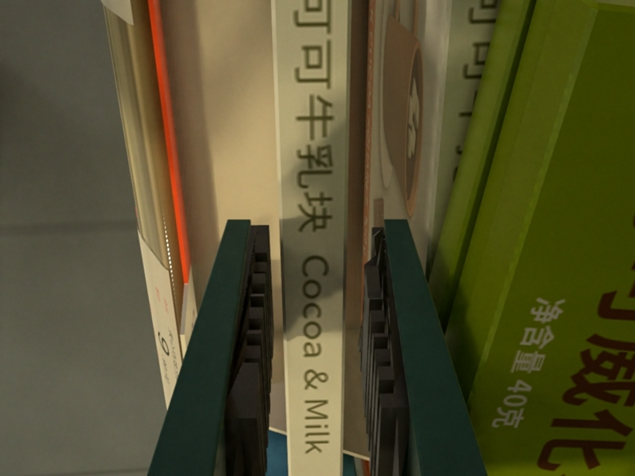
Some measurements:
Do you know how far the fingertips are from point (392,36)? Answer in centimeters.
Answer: 5.6
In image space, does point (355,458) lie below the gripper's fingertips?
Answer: yes
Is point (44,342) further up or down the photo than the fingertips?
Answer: down
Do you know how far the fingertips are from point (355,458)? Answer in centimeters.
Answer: 11.0
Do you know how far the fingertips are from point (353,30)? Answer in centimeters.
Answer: 8.4
